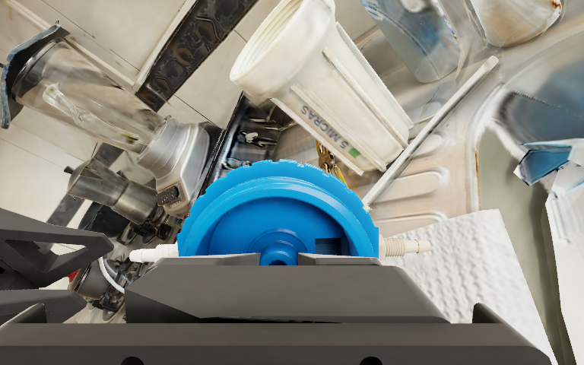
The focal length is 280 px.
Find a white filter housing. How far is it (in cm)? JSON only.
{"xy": [351, 93], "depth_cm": 26.0}
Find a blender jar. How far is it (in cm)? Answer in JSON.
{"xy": [62, 96], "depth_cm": 42.4}
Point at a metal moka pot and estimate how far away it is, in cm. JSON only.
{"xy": [112, 195], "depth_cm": 79.9}
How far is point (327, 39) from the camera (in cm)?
23.1
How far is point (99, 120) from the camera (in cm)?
45.3
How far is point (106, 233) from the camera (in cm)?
97.1
